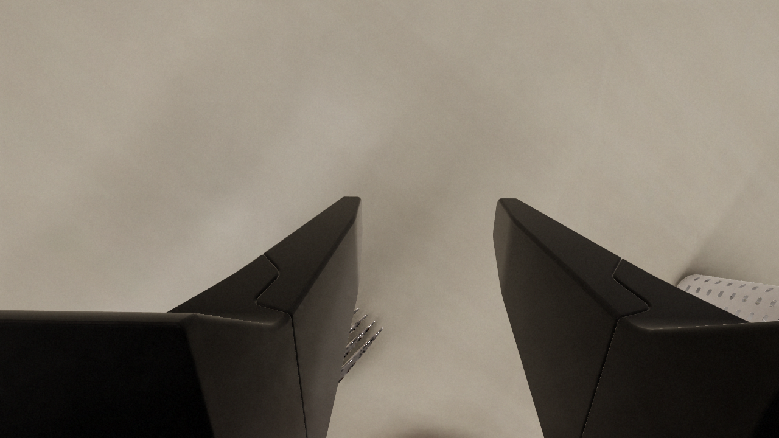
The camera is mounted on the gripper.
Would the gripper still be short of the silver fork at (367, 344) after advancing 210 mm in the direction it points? no
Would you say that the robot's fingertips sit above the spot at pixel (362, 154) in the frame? no
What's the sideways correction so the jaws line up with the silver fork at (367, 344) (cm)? left by 2.2 cm
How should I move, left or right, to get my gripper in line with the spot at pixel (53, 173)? left
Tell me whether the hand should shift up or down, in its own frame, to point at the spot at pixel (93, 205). down
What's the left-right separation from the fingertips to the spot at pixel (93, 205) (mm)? left by 148 mm
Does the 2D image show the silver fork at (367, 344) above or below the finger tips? below
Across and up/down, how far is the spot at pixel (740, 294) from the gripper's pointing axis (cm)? right by 18.8 cm / down by 11.9 cm
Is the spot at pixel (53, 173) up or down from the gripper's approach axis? down
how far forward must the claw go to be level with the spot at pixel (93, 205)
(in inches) about 3.9 in
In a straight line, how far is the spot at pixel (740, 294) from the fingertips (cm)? about 25.5 cm
